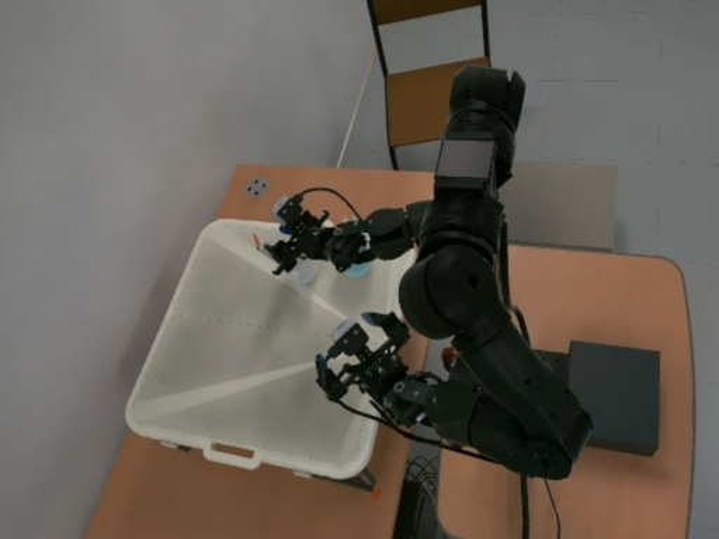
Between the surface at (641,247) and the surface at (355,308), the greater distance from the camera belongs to the surface at (641,247).
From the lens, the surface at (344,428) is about 1.19 m away.
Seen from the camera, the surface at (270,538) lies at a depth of 1.33 m.
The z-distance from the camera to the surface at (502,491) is 1.27 m.
